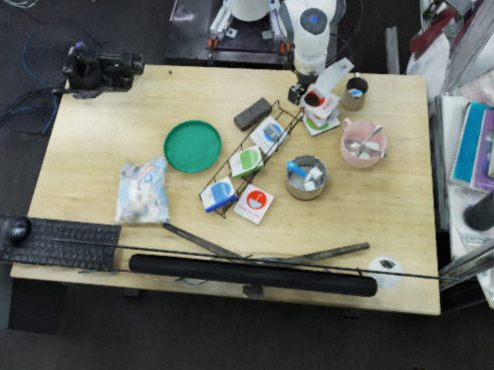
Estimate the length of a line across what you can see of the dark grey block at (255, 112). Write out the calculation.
Real span ≈ 13.0 cm
Opposite edges: (236, 126), (269, 103)
Span in pixels = sqrt((269 - 236)^2 + (126 - 103)^2) = 40 px
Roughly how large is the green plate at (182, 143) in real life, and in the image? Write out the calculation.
Real span ≈ 18.5 cm
Opposite edges: (163, 146), (221, 146)
Span in pixels = 221 - 163 = 58 px
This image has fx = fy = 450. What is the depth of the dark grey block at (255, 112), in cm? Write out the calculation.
Depth = focal length * real span / span in pixels = 450 * 13.0 / 40 = 146.2 cm
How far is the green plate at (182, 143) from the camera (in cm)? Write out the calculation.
Depth = focal length * real span / span in pixels = 450 * 18.5 / 58 = 143.5 cm
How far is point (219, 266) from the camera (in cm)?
89.3
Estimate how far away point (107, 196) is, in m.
1.40
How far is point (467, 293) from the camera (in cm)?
146.6
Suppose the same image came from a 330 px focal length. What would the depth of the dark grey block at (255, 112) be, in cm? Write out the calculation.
Depth = focal length * real span / span in pixels = 330 * 13.0 / 40 = 107.2 cm
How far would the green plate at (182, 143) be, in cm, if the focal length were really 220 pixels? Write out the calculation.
Depth = focal length * real span / span in pixels = 220 * 18.5 / 58 = 70.2 cm
